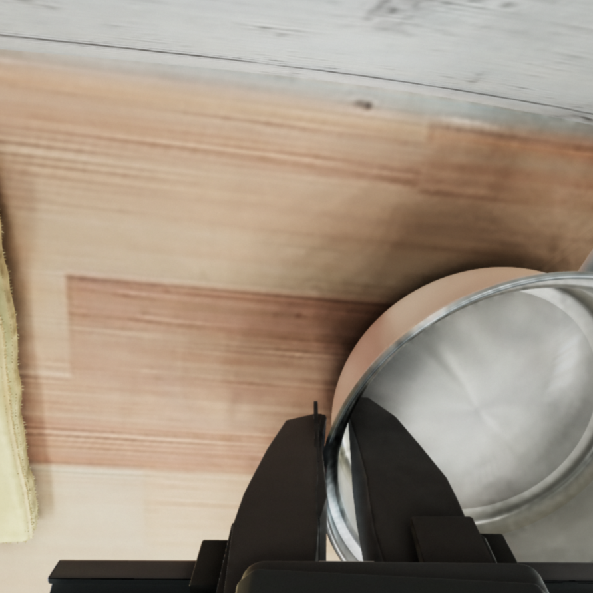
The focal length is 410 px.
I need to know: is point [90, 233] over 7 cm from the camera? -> yes
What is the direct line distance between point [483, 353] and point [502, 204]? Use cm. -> 4.3
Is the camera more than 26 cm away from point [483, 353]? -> no
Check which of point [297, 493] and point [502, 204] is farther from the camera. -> point [502, 204]
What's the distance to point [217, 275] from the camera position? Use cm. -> 11.1
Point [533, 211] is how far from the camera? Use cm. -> 10.8
